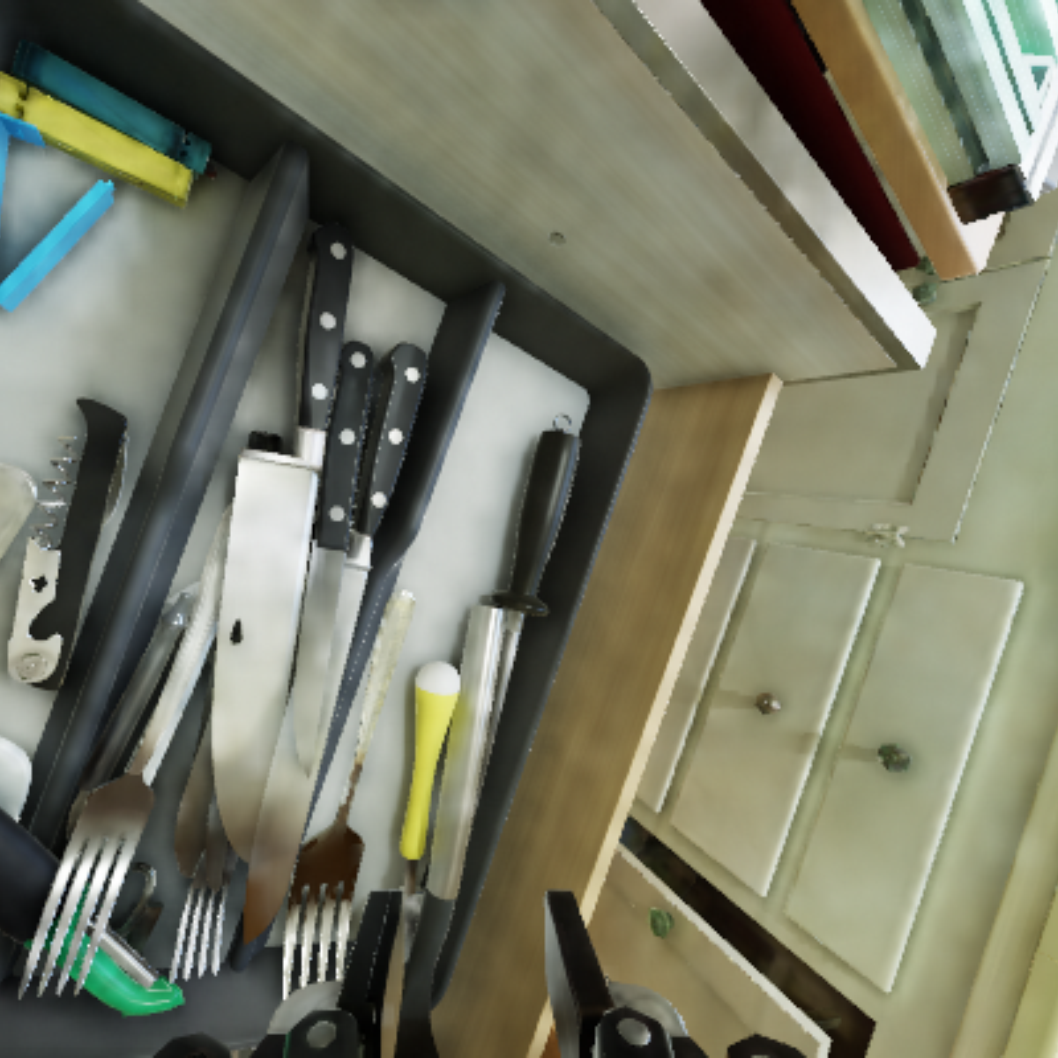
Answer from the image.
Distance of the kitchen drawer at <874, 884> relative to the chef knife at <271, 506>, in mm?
758 millimetres

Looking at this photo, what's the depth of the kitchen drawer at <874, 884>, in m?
0.563 metres

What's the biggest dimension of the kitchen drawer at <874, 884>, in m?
0.460 metres

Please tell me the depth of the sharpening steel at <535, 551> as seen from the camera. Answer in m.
0.299 metres

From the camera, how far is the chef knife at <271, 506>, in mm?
240 millimetres

